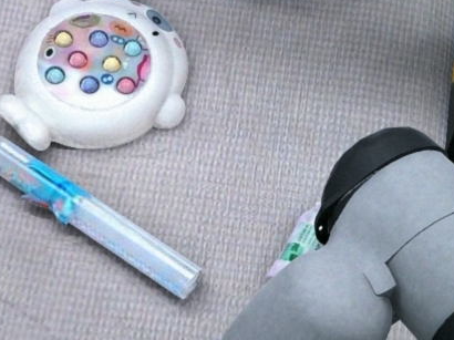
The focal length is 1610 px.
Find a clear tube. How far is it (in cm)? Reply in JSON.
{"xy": [1, 150], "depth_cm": 195.7}
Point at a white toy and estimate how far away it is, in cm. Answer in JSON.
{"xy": [63, 89], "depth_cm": 199.4}
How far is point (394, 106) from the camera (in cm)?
204.1
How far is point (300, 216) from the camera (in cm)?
192.9
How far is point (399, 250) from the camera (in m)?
1.216
